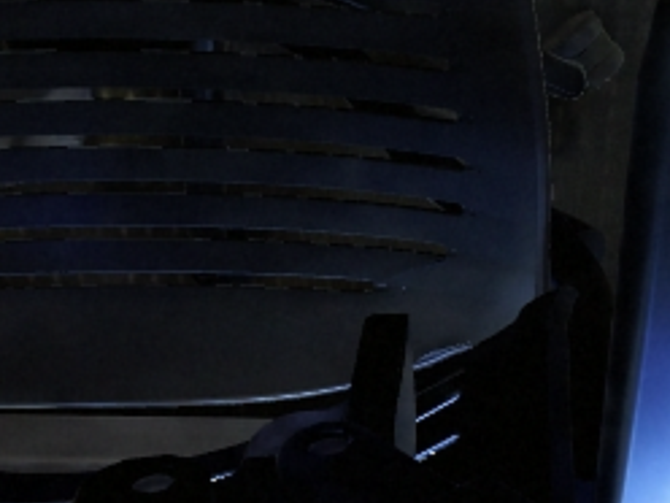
Of the point at (641,244) and the point at (493,374), is the latter farther from the camera?

yes

From the point at (493,374), how far is the point at (76,344), in cm? Number only.

28.0

From where this photo was taken, how far away is the point at (139,196), in cm? Number only.

55.5

The point at (25,379) is how far from the camera, in cm? Number only.

57.5

farther from camera: the point at (76,425) or the point at (168,20)?

point at (76,425)

What's the camera's distance to the point at (76,344), in cm? Number only.

57.1

What distance separates the point at (641,244) from the point at (76,425), in cm? Number only.

82.7

